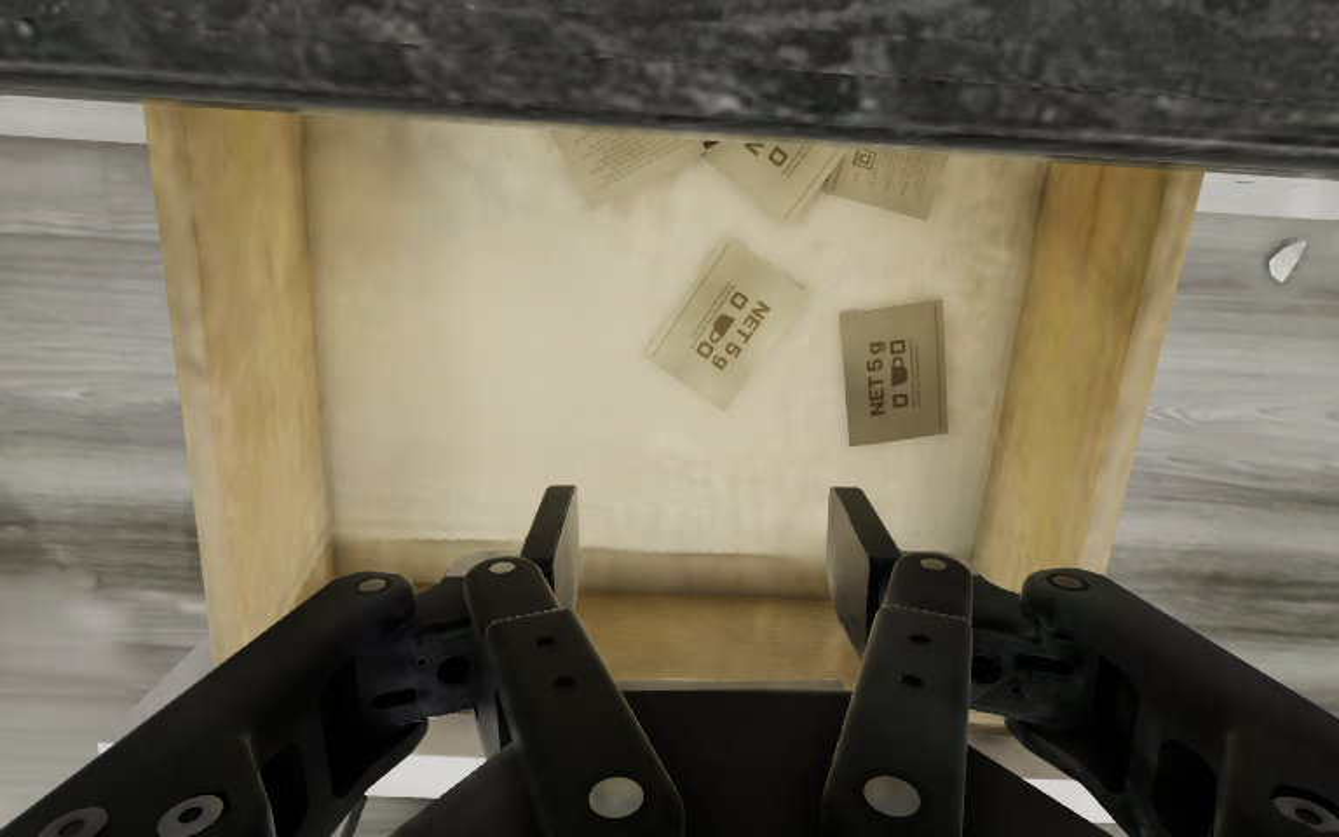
[request] Give me the width of the brown packet at pixel (x=914, y=398), please.
[reply] 4.5 centimetres.
[request] Planning a pinch grasp: is the sugar packet at pixel (x=734, y=309) narrower than the 3 centimetres finger gap? Reply YES or NO.
[reply] NO.
[request] How long is it, the sugar packet at pixel (x=734, y=309)?
[reply] 6.4 centimetres.
